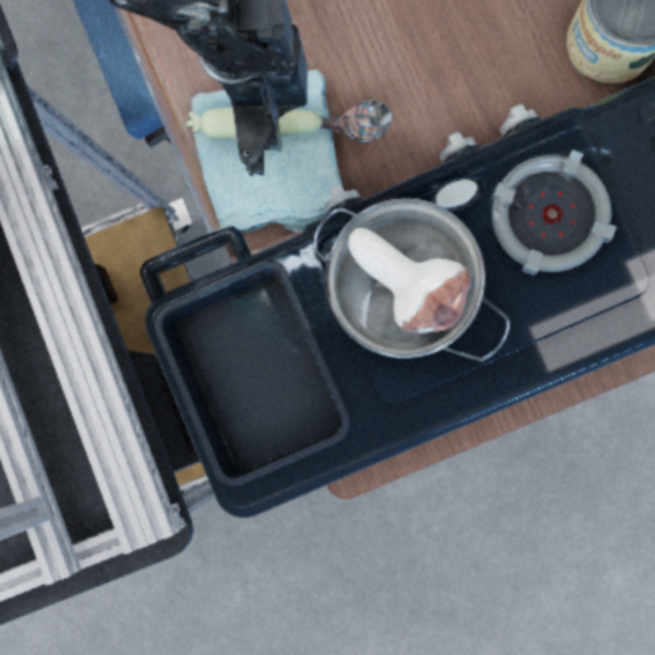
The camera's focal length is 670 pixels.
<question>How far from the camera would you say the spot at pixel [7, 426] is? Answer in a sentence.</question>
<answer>The spot at pixel [7, 426] appears at a camera distance of 52.2cm.</answer>
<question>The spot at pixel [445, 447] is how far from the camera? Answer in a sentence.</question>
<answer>In camera coordinates, the spot at pixel [445, 447] has a depth of 49.5cm.</answer>
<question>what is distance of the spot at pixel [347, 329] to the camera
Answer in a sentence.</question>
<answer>The scene depth at the spot at pixel [347, 329] is 41.9cm.</answer>
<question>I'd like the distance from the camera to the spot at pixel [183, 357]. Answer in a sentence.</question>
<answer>The image puts the spot at pixel [183, 357] at a depth of 49.2cm.</answer>
